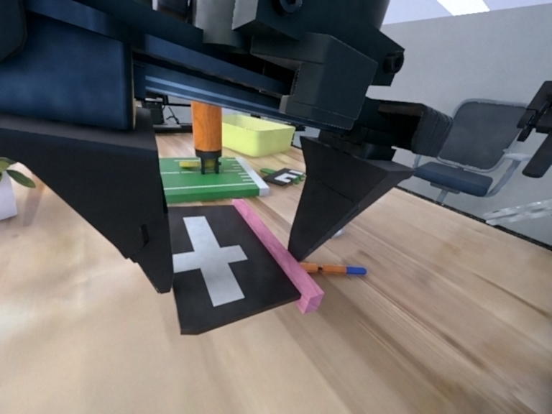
Q: distance from camera to the rod at column 339, row 270? Tell me briefly.
A: Estimated at 218 millimetres.
Q: Tell me if the black plate at column 281, row 175 is nearer to the camera than 800 millimetres.
A: yep
Q: From this vantage point, how far off is the panel at column 231, row 288? Tell me briefly.
A: Depth: 100 millimetres.
Q: Can you tell me which is farther away, the yellow bin at column 259, row 140 or the point at column 213, row 221? Tell me briefly.
A: The yellow bin at column 259, row 140.
Q: Could you estimate how far the point at column 368, row 256 is from the camera? Answer in a sentence.
A: I'd say 254 millimetres.
Q: What's the camera depth reading for the point at column 113, row 34? Tell me briefly.
A: About 36 millimetres from the camera.
Q: Depth of the point at column 484, row 357 from the viewer? Answer in a sentence.
A: The point at column 484, row 357 sits about 163 millimetres away.
Q: Compared with the point at column 21, row 182, is the point at column 400, row 164 farther from the camera?
A: nope
